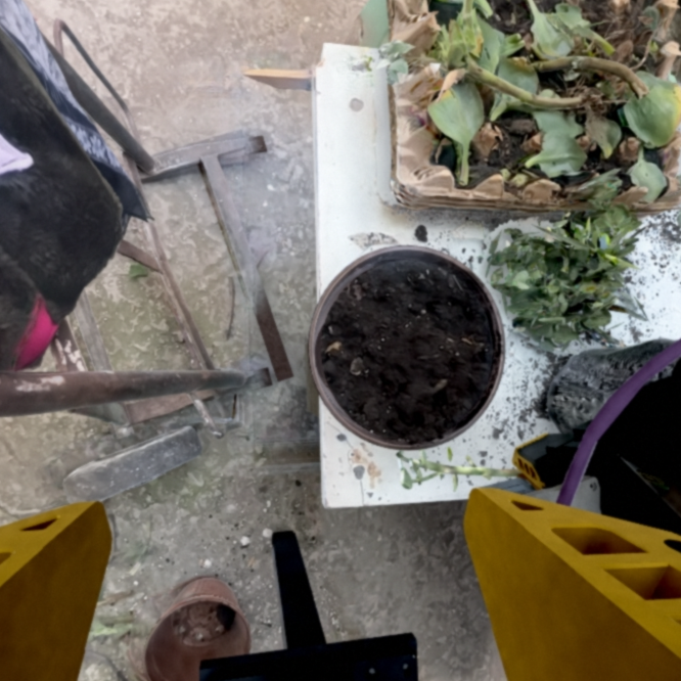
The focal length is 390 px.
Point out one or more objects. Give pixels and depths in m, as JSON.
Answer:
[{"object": "green cutting", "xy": [405, 480], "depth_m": 0.343}, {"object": "brown pot", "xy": [210, 604], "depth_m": 0.623}]

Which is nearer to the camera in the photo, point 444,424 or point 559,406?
point 444,424

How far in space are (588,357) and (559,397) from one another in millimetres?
50

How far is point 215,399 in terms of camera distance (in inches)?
26.39

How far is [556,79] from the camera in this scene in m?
0.414

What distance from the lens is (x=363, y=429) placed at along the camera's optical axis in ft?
0.985

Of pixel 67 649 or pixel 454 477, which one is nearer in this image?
pixel 67 649

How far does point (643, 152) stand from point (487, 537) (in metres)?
0.492

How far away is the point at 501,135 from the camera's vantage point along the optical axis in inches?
15.09

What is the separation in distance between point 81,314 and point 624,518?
2.212 ft

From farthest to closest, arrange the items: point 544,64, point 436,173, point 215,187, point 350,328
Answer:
point 215,187
point 544,64
point 436,173
point 350,328

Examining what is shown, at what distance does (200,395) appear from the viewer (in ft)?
2.163

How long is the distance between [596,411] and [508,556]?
0.369 meters

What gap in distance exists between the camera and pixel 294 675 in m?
0.336

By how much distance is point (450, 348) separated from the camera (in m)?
0.315

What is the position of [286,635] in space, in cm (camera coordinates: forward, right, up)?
(40.3, -6.2, -32.8)

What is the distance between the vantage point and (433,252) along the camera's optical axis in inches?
12.18

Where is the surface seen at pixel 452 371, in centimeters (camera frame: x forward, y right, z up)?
(31.3, 8.4, -2.8)
